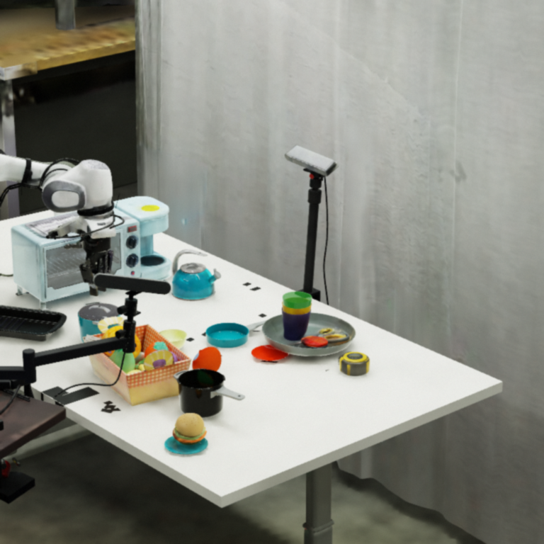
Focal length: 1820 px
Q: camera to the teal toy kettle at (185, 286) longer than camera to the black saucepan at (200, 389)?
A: yes
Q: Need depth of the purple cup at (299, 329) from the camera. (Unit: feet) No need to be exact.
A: approx. 16 ft
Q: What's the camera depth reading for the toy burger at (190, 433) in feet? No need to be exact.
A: approx. 14 ft
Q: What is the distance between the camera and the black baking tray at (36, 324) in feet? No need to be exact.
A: approx. 16 ft
